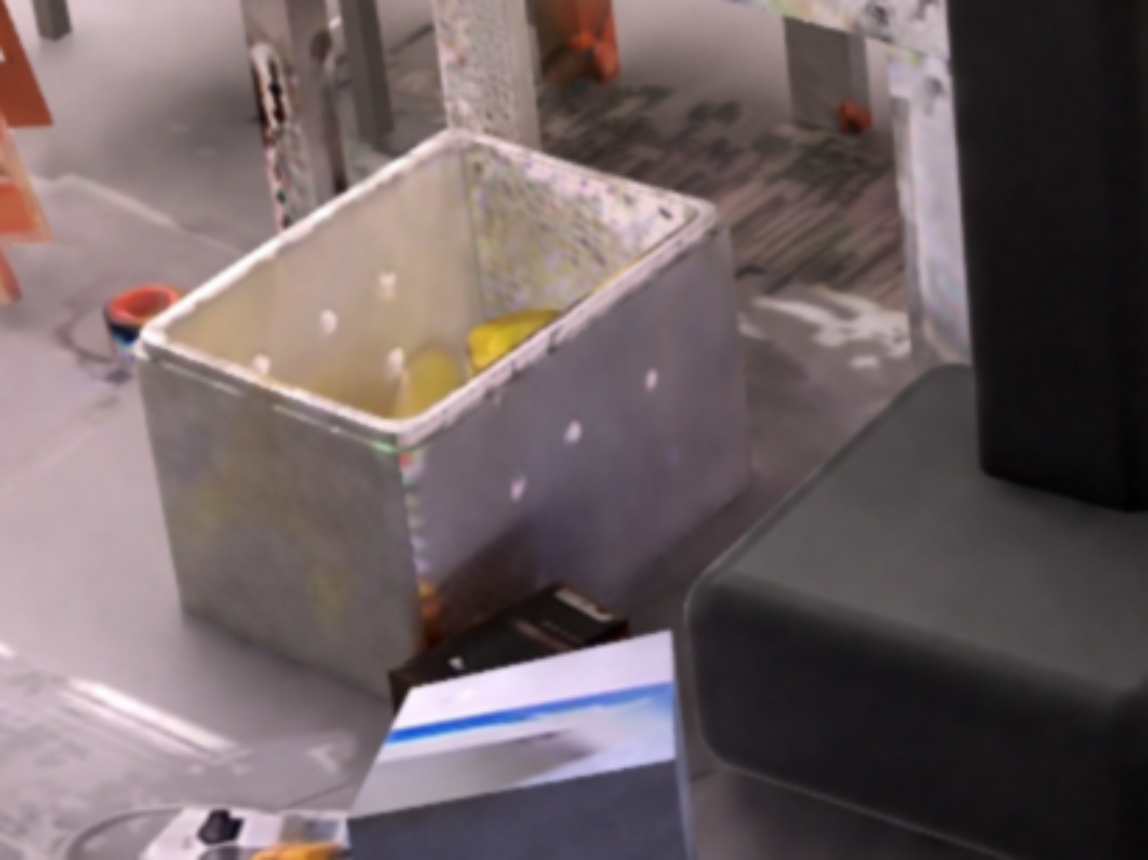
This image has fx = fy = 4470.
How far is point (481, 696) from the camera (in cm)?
375.8
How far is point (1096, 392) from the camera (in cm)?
383.5
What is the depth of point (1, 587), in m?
4.514
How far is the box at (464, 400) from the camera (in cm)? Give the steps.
True size: about 63.8 cm
Opposite edges: (176, 585), (728, 233)
Size in the image = sqrt((728 - 176)^2 + (585 - 233)^2) = 655 px
Depth = focal length * true size / size in the image = 4470 * 63.8 / 655 = 435.4 cm
